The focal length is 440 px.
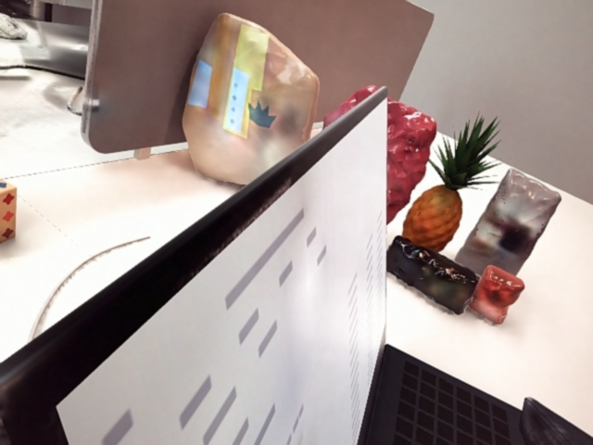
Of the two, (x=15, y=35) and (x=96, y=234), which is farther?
(x=15, y=35)

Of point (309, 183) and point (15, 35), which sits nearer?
point (309, 183)

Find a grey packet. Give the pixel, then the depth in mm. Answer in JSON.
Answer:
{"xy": [510, 234], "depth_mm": 642}

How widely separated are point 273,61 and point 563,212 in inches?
39.26

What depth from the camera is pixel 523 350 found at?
56.3cm

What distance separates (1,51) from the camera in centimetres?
86.1

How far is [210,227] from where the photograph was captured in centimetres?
9.8

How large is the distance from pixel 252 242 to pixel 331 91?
100.9 cm

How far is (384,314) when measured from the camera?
1.400ft

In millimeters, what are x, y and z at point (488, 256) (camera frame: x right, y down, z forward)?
(288, 51, 666)

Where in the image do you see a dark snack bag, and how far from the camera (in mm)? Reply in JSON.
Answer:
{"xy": [439, 272], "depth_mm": 570}

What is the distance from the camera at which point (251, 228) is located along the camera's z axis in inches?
4.65

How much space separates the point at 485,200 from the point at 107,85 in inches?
34.03

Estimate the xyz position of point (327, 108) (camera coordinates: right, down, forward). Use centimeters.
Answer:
(7.7, -28.2, 110.4)

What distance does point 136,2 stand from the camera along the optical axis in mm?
528

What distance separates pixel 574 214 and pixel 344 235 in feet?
4.091

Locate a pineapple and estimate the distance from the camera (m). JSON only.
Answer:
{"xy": [426, 224], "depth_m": 0.629}

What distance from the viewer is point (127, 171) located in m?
0.624

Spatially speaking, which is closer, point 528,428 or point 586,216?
point 528,428

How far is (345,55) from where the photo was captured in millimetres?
1036
